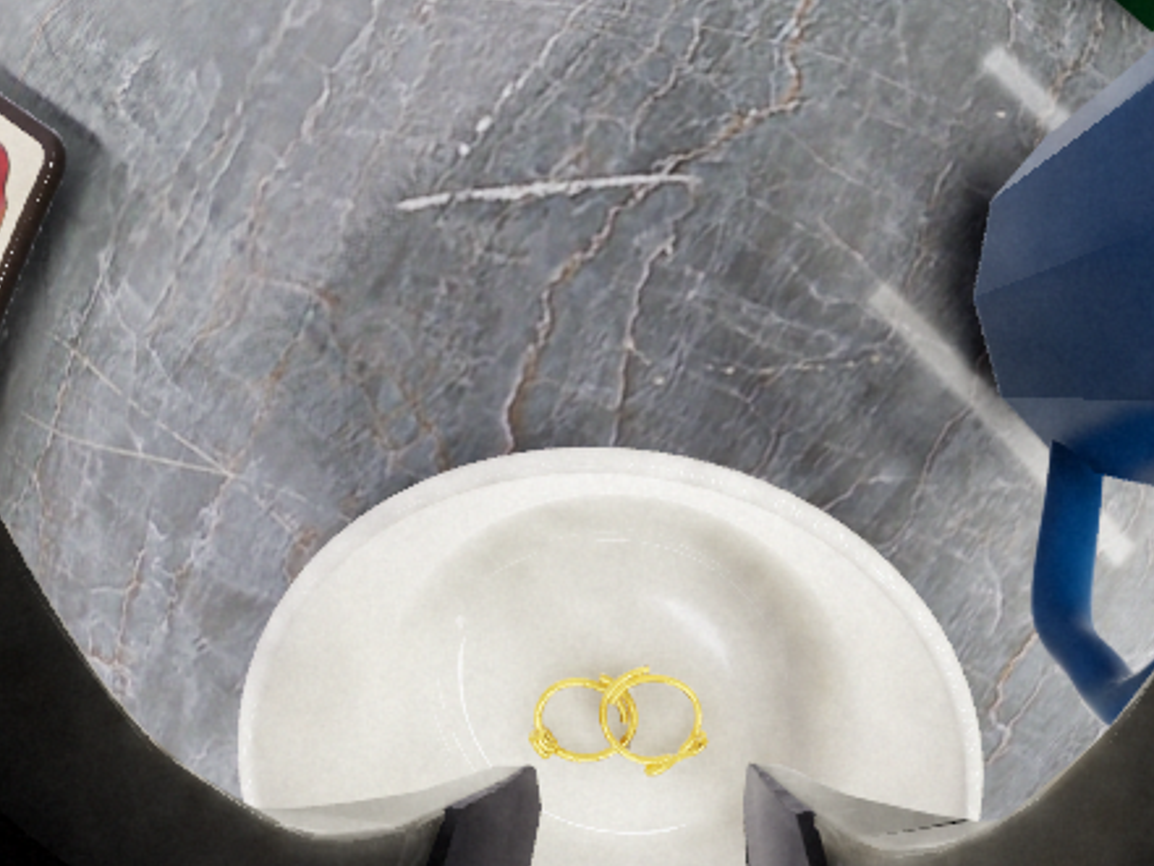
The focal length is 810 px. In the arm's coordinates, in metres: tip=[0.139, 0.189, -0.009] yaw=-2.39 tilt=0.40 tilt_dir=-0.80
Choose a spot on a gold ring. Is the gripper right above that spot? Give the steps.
Gold ring: pixel (652, 770)
Where the gripper would land: (642, 657)
Error right in the image ≈ 0.002 m
Error up in the image ≈ -0.024 m
Image right, in the arm's axes = (cos(yaw), sin(yaw)) = (cos(-2.39), sin(-2.39)) = (-0.731, -0.683)
Image up, in the arm's axes = (-sin(yaw), cos(yaw)) = (0.683, -0.731)
Move = error right × image right + error up × image up = 0.002 × (-0.731, -0.683) + (-0.024) × (0.683, -0.731) = (-0.018, 0.016) m
Goal = tip + move = (0.139, 0.189) + (-0.018, 0.016) = (0.121, 0.205) m
Length of the move = √((-0.018)² + 0.016²) = 0.024 m
Lined up (within 0.02 m)? 0.024 ≥ 0.02, so no
